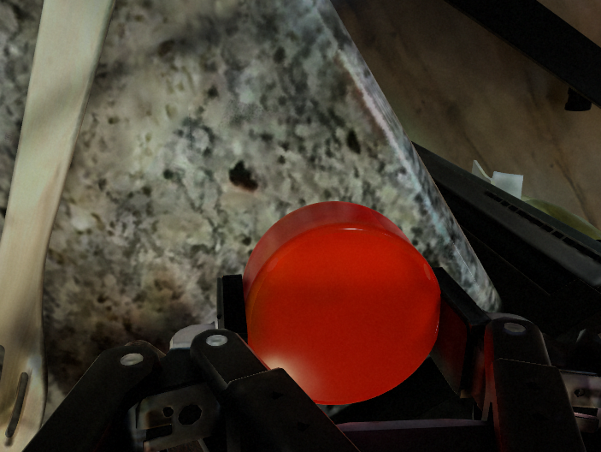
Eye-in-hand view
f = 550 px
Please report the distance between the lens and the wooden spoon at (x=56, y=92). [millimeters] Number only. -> 215
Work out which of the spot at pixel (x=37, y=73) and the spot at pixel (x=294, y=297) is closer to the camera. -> spot at pixel (x=294, y=297)
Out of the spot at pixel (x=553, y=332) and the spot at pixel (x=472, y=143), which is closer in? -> spot at pixel (x=553, y=332)
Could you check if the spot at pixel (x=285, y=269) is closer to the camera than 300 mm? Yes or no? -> Yes
